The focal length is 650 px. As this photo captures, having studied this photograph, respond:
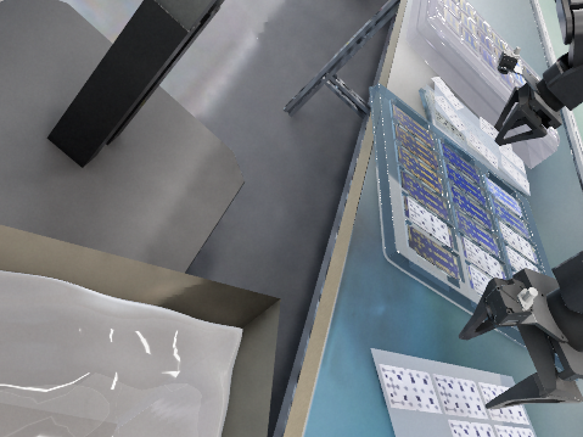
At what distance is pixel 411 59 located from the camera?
1.261m

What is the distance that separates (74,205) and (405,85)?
2.005 feet

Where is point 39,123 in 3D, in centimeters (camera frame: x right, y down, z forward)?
(-45.1, -17.0, 117.7)

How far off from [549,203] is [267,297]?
26.85 inches

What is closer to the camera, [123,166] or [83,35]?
[123,166]

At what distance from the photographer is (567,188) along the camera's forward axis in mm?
1476

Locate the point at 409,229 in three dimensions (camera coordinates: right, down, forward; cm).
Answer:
(14.9, 1.4, 82.1)

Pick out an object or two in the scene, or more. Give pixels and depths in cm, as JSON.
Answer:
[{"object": "blue board", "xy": [410, 185], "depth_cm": 89.8}, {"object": "white dotted tile", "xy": [453, 397], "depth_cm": 68.8}, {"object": "backing sheet", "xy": [415, 431], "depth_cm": 61.5}]

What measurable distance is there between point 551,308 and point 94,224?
80.5cm

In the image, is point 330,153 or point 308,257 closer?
point 308,257

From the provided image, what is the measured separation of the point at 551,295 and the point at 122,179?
874 mm

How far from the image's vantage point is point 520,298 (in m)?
0.503

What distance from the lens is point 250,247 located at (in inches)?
69.76

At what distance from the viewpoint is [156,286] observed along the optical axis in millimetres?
897

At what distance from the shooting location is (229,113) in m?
2.083

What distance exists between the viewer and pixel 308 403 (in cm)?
55.7

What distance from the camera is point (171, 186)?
1.312 m

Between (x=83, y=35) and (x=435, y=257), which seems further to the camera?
(x=83, y=35)
